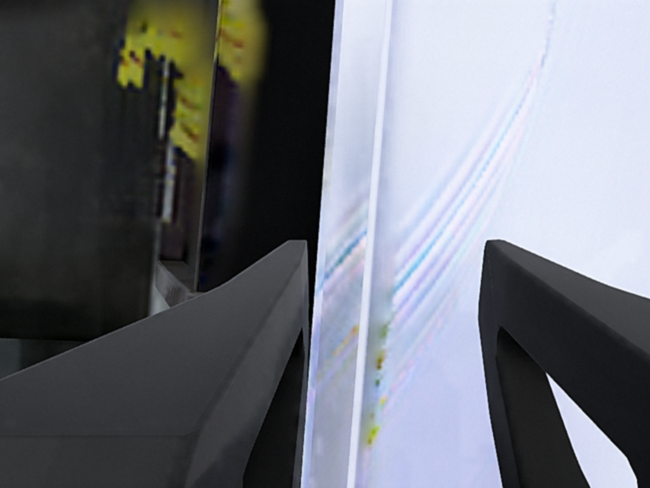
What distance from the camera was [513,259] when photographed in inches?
4.04

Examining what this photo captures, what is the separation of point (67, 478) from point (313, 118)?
845mm

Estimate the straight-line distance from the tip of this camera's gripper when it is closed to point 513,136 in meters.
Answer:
0.10

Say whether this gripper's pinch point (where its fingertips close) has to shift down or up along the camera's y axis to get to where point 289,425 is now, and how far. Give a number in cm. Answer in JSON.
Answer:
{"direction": "down", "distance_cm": 1.8}

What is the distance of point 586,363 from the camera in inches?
2.97

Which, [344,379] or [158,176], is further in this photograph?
[158,176]

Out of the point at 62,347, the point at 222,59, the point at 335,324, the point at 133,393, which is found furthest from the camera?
the point at 62,347

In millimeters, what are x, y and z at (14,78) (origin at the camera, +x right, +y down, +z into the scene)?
(-359, -192, 952)

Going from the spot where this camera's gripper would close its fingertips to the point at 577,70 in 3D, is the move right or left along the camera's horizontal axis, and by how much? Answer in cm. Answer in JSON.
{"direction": "right", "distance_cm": 5.5}

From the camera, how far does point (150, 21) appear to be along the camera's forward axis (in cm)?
99.2

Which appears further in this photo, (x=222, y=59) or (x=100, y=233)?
(x=100, y=233)

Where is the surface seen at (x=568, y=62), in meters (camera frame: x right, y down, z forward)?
(0.063, -0.047, 0.210)

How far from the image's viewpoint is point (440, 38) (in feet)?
0.65

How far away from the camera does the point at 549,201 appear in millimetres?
214

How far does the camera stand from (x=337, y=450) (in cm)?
17.2

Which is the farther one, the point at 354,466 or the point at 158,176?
the point at 158,176

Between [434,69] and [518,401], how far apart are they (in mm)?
111

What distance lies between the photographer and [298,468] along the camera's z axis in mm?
108

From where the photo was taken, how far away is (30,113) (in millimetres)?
964

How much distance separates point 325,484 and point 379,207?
6.6 cm

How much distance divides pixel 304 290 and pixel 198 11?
0.96 m

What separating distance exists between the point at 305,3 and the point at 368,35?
0.72 meters

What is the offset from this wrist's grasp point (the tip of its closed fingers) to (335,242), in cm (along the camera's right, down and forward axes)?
(-0.8, -0.5, 4.2)

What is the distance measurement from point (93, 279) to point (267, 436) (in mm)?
954

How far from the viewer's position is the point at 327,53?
871 mm

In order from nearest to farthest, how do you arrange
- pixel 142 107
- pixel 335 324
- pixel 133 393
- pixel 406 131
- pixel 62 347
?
1. pixel 133 393
2. pixel 335 324
3. pixel 406 131
4. pixel 62 347
5. pixel 142 107

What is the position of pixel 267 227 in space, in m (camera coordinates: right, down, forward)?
(-0.061, -0.018, 0.878)
